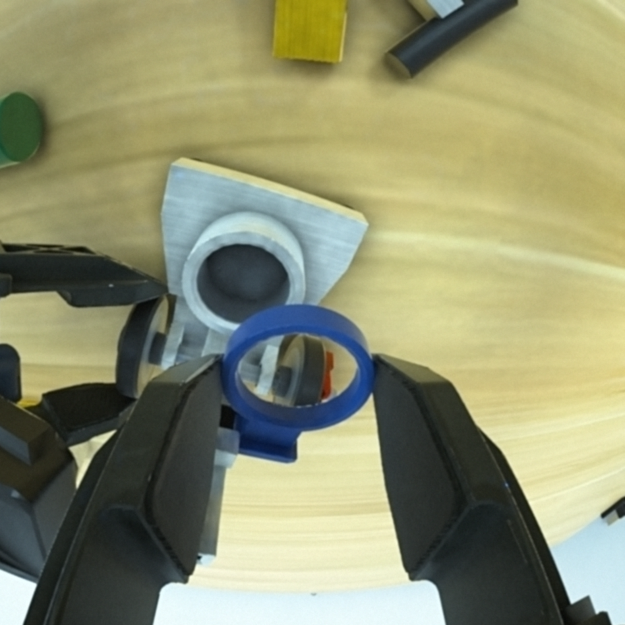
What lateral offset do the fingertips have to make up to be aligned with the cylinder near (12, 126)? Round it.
Left: 11 cm.

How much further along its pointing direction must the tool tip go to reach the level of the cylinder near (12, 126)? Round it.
Approx. 4 cm.

